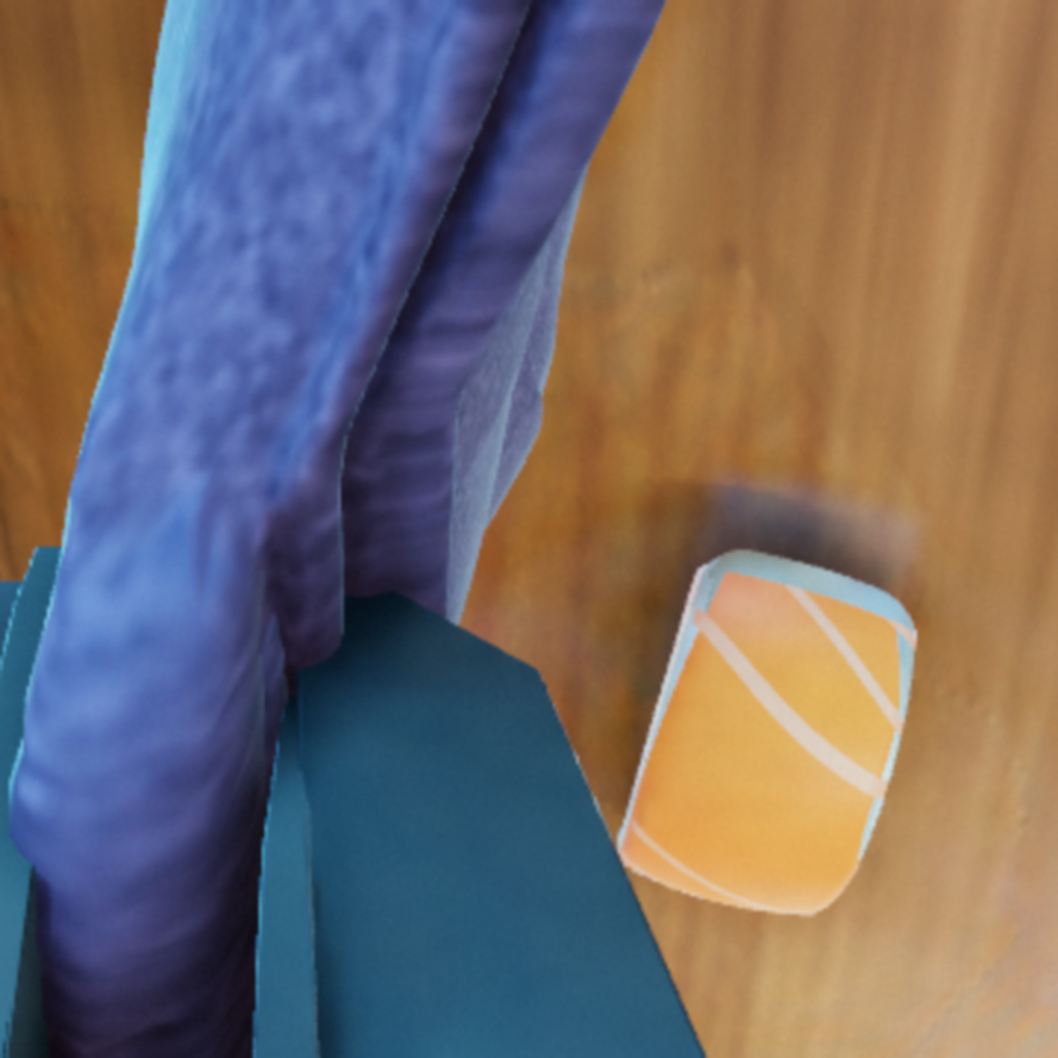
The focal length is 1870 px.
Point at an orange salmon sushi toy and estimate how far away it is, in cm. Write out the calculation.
Position in the image: (700, 821)
Edges: (658, 702), (889, 771)
Apparent size = sqrt((889 - 658)**2 + (771 - 702)**2) = 241 px
Actual size ~ 2.8 cm
Depth = focal length * actual size / apparent size = 1870 * 2.8 / 241 = 21.7 cm
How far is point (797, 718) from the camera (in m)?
0.218
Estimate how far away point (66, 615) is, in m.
0.074
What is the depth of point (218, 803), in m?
0.074
